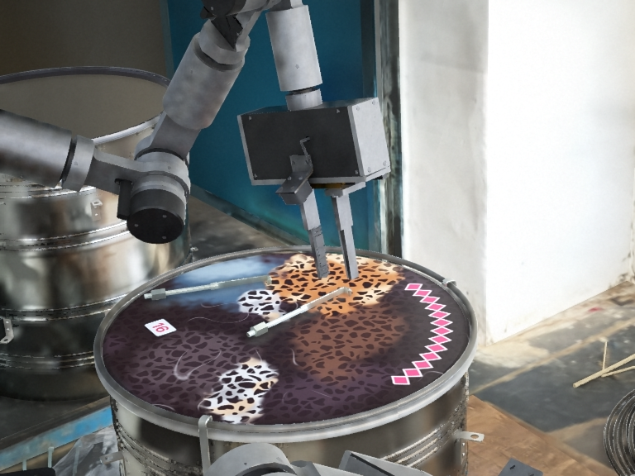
Of the white rod near (261,328) and the spot at (2,204), the one with the larger depth is the spot at (2,204).
The spot at (102,256) is at a depth of 2.05 m.
The depth of the spot at (275,337) is 1.35 m.
From the lens, the spot at (392,299) is about 1.42 m away.
